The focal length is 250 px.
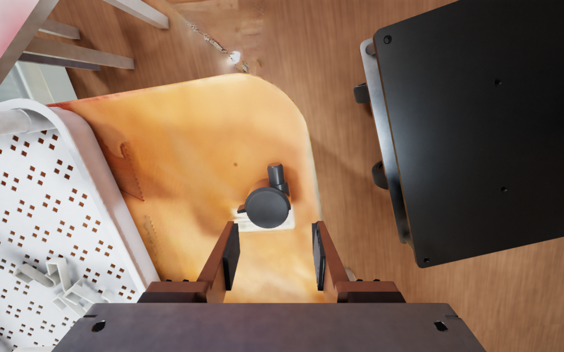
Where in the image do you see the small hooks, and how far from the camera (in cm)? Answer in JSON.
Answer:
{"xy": [76, 287], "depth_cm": 24.6}

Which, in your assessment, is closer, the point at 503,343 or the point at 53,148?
the point at 53,148

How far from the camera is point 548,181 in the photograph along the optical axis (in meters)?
0.45

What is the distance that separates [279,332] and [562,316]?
1.56 m

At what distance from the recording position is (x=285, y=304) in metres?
0.10

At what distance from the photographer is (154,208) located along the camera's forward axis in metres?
0.23

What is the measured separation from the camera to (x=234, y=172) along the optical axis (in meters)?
0.22

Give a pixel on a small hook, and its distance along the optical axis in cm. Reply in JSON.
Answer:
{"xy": [24, 276], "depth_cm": 25.3}

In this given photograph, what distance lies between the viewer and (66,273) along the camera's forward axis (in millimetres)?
252

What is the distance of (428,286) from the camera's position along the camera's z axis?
0.99m

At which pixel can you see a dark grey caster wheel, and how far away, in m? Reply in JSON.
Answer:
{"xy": [275, 194], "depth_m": 0.195}

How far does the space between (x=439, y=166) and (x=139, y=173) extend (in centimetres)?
47.4

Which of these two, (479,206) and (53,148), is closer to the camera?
(53,148)

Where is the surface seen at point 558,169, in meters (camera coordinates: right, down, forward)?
(0.496, -0.012, 0.444)

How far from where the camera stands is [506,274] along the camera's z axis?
0.96m

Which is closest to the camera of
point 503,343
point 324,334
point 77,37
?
point 324,334

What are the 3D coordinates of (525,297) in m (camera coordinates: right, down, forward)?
(0.972, 0.484, 0.990)

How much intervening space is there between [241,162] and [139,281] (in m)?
0.14

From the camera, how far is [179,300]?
104 millimetres

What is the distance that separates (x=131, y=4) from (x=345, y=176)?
2.460ft
